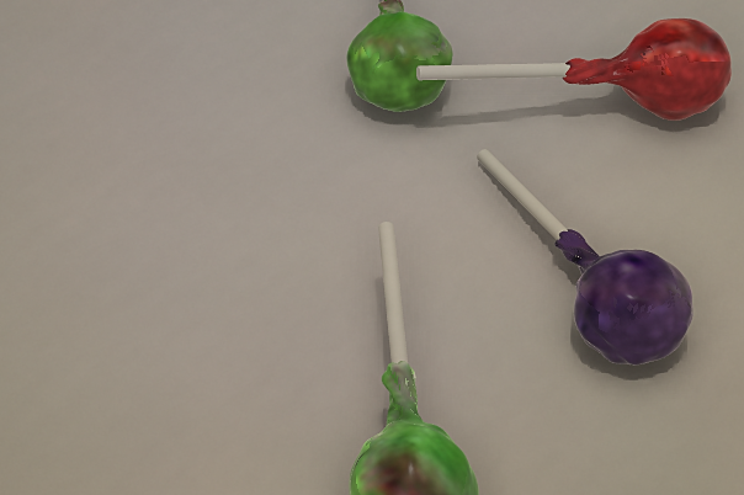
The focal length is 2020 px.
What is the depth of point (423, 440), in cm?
41.2
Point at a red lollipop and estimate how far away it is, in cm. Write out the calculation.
Location: (674, 81)
Edges: (416, 69), (731, 69)
Apparent size = 731 - 416 = 315 px
Actual size ~ 8.2 cm
Depth = focal length * actual size / apparent size = 2020 * 8.2 / 315 = 52.6 cm
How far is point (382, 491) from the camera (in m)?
0.407
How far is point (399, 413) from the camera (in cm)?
42.7
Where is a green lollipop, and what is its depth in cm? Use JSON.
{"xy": [404, 446], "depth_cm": 41.0}
